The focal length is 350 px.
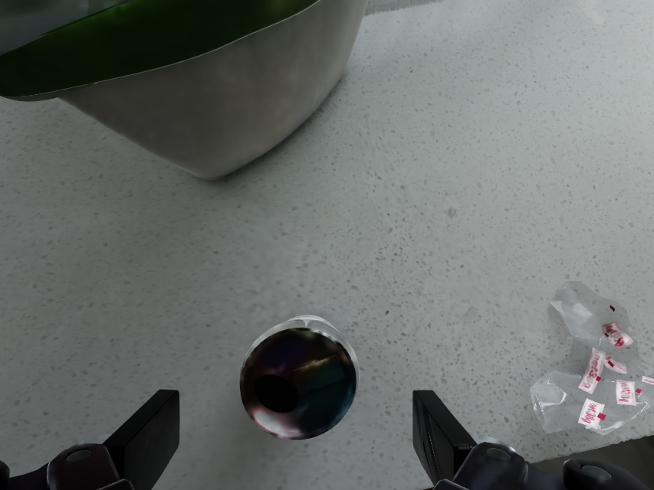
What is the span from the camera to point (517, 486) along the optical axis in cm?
7.4

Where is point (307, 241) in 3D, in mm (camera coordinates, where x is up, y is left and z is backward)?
(3, 19, -324)

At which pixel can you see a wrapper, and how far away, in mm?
[563,395], 287 mm

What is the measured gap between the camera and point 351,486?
0.952 ft

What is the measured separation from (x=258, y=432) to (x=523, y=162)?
1.152 ft

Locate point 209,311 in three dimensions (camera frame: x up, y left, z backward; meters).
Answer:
(-0.061, 0.107, -0.309)

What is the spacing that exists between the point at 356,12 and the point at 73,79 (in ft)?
0.668

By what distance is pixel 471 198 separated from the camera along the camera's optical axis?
1.109ft

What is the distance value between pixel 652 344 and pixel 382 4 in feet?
1.369

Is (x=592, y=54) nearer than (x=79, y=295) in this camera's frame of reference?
No

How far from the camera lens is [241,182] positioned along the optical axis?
1.086 ft

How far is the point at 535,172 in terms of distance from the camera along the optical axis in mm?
345

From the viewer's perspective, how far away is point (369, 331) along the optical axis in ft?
1.025

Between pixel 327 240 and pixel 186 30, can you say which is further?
pixel 327 240

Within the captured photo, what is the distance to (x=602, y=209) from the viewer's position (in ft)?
1.121

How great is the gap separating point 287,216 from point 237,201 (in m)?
0.051

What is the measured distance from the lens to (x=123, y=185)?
0.325m
